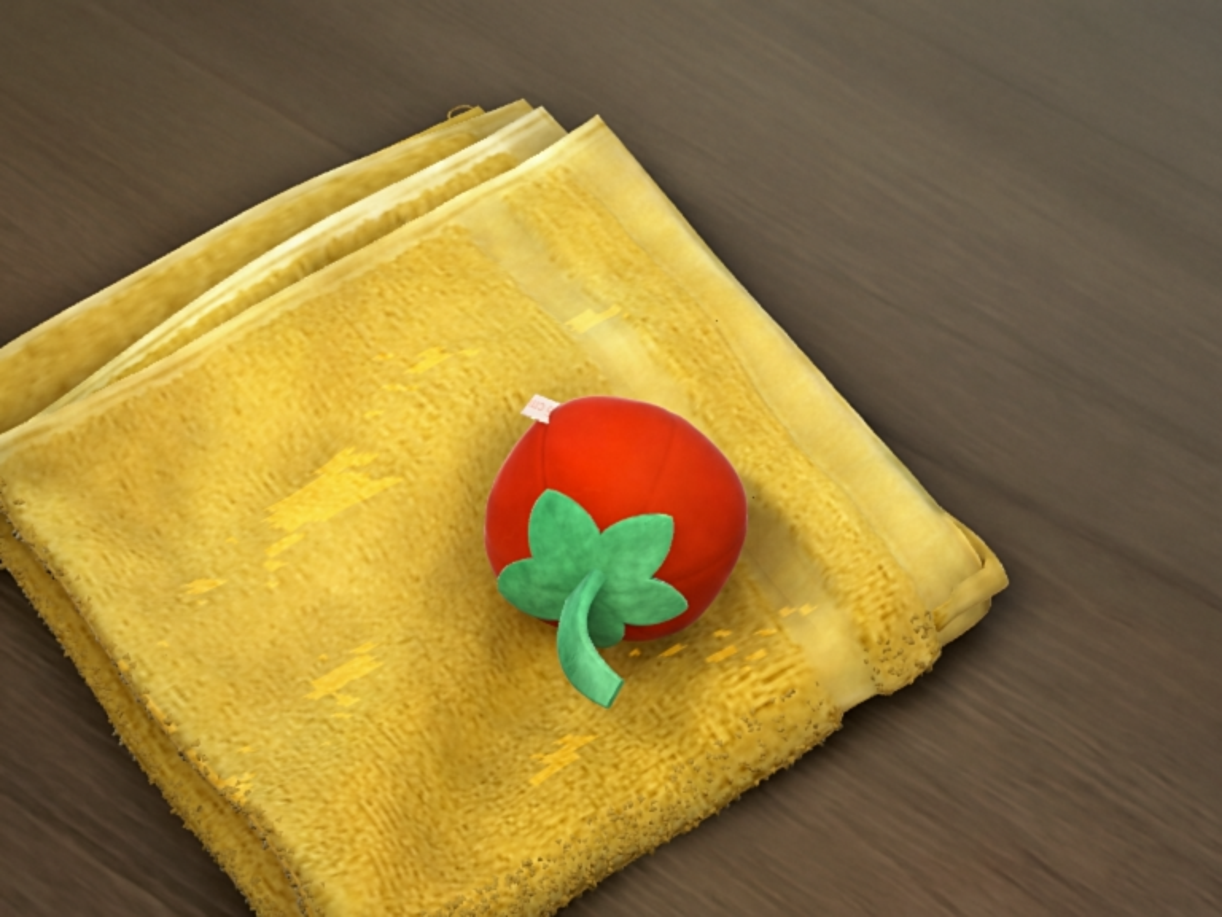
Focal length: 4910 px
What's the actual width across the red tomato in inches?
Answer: 2.1
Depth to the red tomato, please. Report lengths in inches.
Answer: 40.2
